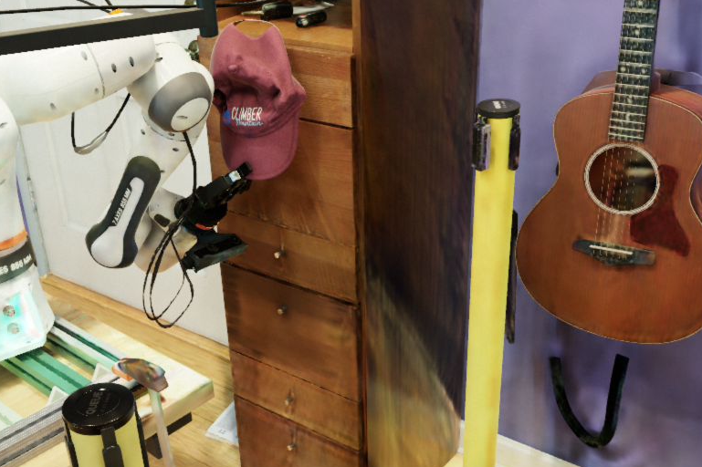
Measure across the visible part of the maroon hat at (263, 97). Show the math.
Actual size ≈ 16.3 cm
Opposite edges: (215, 107), (304, 89)
Size in the image = √((304 - 215)² + (107 - 89)²) = 91 px
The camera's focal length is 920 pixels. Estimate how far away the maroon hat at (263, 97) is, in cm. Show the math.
Distance = focal length × actual size / size in the image = 920 × 16.3 / 91 = 164.8 cm
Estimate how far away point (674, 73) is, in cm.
151.9
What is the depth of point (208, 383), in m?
1.339
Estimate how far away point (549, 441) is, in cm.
210.1
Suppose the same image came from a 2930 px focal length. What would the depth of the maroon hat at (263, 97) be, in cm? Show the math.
Distance = focal length × actual size / size in the image = 2930 × 16.3 / 91 = 524.8 cm
